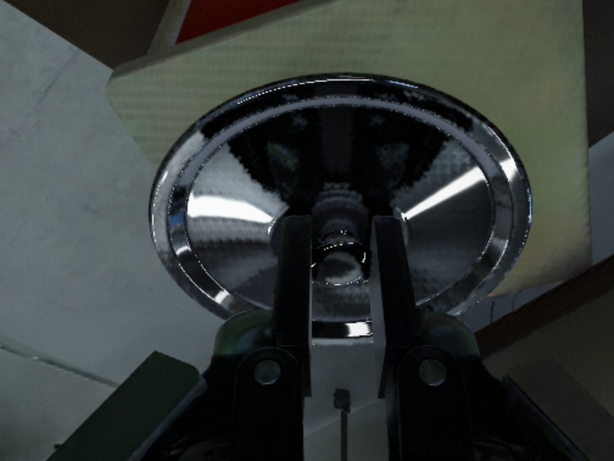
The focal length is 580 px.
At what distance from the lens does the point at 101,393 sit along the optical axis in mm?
1939

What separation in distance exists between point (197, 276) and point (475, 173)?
3.18 inches

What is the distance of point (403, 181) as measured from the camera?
137 millimetres

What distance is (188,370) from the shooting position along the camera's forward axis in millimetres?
103

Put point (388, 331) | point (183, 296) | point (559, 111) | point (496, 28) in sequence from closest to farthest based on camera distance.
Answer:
point (388, 331), point (496, 28), point (559, 111), point (183, 296)

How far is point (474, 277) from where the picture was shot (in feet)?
0.536

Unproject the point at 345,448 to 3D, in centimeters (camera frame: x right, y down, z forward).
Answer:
(11.7, 66.1, 177.9)

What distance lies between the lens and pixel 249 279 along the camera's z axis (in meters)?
0.166

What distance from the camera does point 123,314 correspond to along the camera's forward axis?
5.352 ft

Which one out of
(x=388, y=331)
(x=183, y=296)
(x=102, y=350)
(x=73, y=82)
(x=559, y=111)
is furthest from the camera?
(x=102, y=350)

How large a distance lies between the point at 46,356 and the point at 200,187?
6.094ft

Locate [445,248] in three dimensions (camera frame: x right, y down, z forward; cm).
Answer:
(3.7, 0.5, 15.5)

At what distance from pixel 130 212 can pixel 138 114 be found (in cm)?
121.8

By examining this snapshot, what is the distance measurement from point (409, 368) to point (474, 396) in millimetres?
14

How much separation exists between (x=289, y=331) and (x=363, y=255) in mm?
33

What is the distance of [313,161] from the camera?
134 millimetres

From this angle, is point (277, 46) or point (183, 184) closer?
point (183, 184)

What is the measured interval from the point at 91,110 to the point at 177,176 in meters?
1.118

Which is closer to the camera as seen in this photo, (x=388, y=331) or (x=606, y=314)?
(x=388, y=331)

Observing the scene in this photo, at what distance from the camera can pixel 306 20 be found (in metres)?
0.167

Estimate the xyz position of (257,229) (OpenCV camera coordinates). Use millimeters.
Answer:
(-13, 0, 149)

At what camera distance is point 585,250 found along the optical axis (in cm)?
23.5
